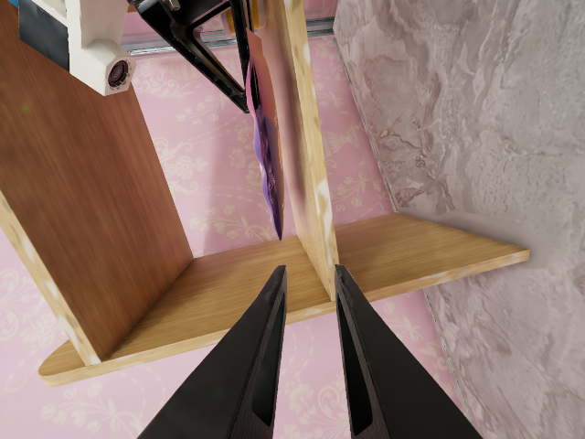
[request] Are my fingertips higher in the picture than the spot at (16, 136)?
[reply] nope
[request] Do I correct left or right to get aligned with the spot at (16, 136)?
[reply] left
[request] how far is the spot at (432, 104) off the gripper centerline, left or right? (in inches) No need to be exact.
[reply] right by 6 inches
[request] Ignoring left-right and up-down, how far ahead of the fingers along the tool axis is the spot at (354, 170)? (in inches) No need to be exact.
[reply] 14 inches
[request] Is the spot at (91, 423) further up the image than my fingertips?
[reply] nope
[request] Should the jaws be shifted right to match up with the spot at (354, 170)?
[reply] yep
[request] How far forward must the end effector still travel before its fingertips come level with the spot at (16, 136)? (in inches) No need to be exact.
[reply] 2 inches
